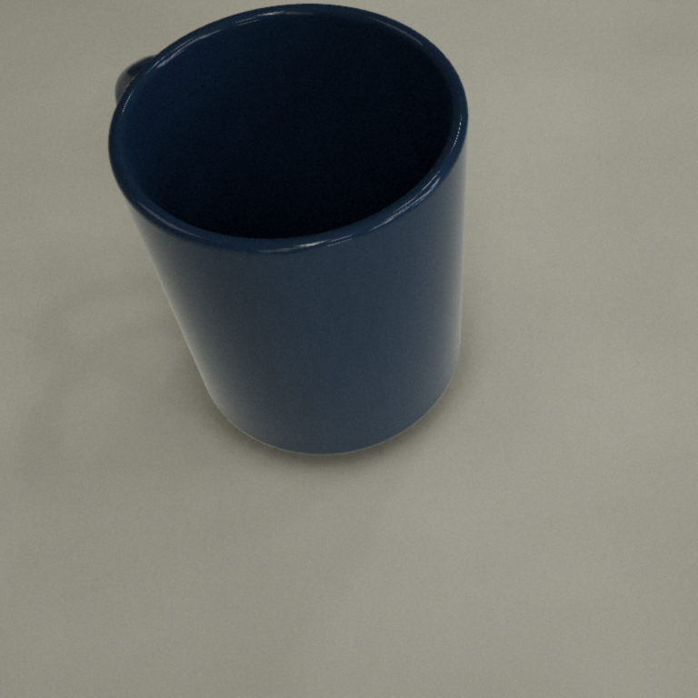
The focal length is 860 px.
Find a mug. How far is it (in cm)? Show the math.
Location: (243, 144)
Opposite edges: (236, 13), (416, 422)
Size in pixels = √((416 - 236)² + (422 - 13)²) = 447 px
Real size ≈ 11.5 cm
Depth = focal length × real size / size in pixels = 860 × 11.5 / 447 = 22.1 cm
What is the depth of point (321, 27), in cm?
21.3
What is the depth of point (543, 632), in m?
0.217
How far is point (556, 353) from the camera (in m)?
0.263
